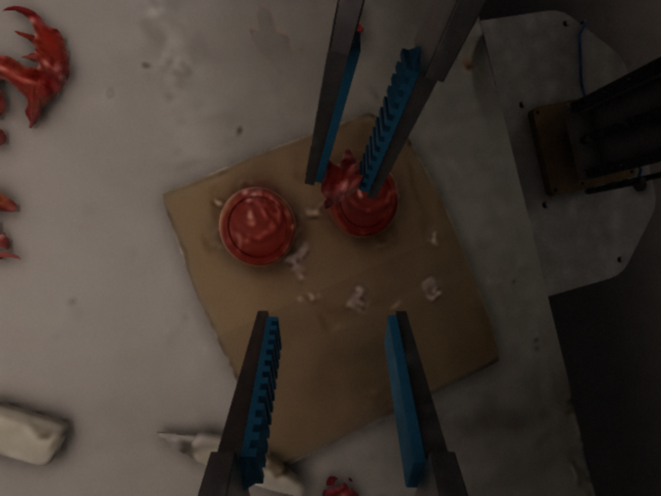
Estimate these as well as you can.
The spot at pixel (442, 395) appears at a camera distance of 21.6 cm.
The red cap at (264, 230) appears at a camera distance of 18.5 cm.
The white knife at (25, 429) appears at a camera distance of 17.3 cm.
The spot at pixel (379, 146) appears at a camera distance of 12.1 cm.
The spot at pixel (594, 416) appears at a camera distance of 113.6 cm.
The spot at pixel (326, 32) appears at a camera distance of 21.1 cm.
